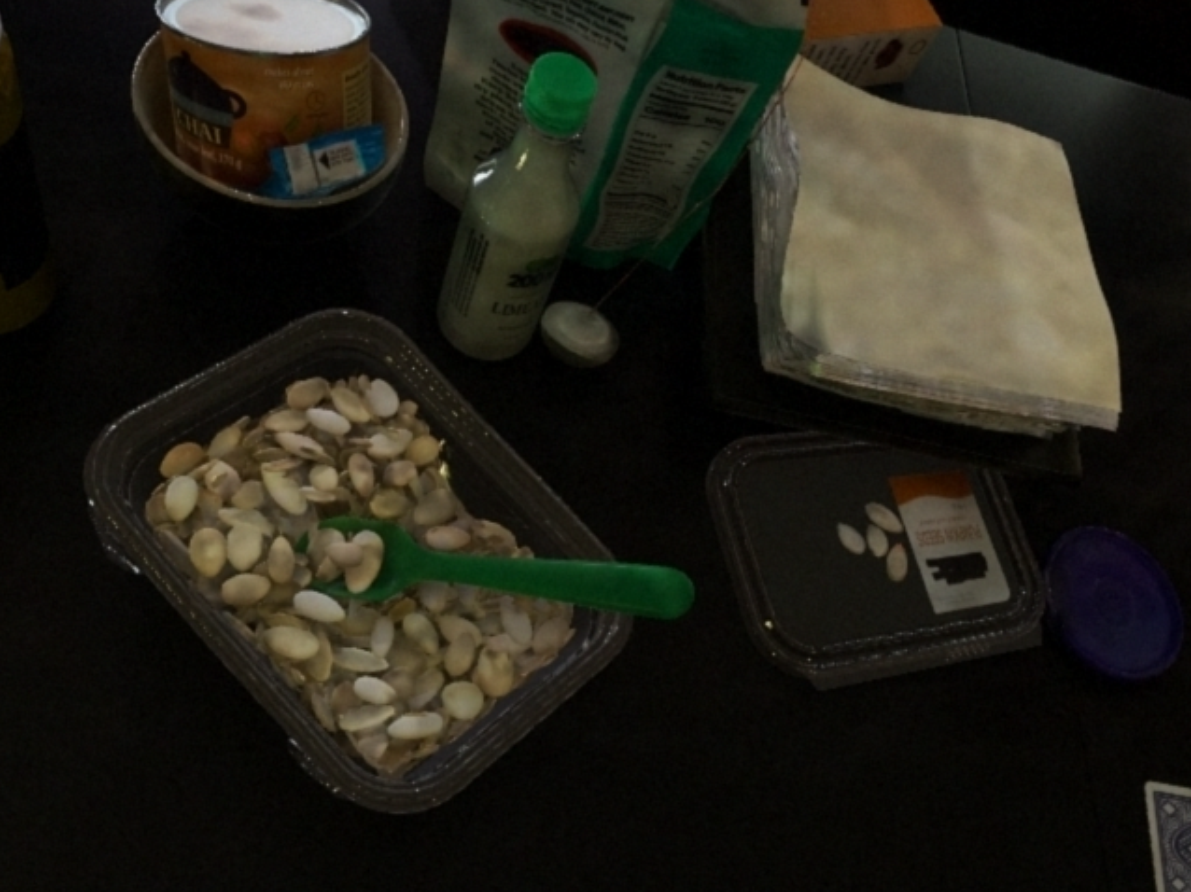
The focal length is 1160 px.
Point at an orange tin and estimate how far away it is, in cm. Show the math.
Location: (262, 99)
Edges: (170, 94), (369, 63)
Span in the image = √((369 − 170)² + (94 − 63)²) = 201 px
Physical span ≈ 8.3 cm
Distance = focal length × physical span ÷ span in the image = 1160 × 8.3 ÷ 201 = 47.9 cm
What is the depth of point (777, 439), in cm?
59.9
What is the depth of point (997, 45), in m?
0.83
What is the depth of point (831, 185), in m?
0.57
